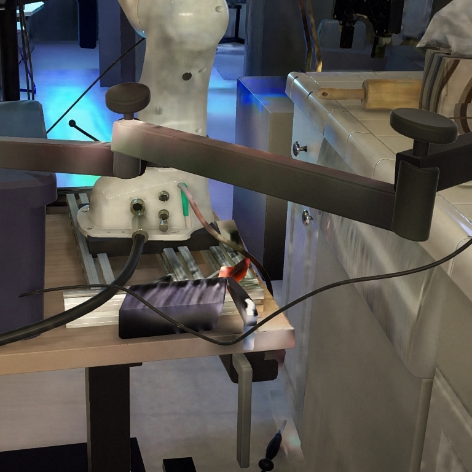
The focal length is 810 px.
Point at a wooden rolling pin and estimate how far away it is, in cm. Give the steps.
Location: (405, 94)
Endpoints: (369, 78), (369, 109)
Apparent size = 109 - 78 = 31 px
Physical size ~ 5.6 cm
Depth = focal length * physical size / apparent size = 810 * 5.6 / 31 = 146.3 cm
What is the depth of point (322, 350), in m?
1.64
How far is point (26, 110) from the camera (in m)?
1.34
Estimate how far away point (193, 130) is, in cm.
123.6
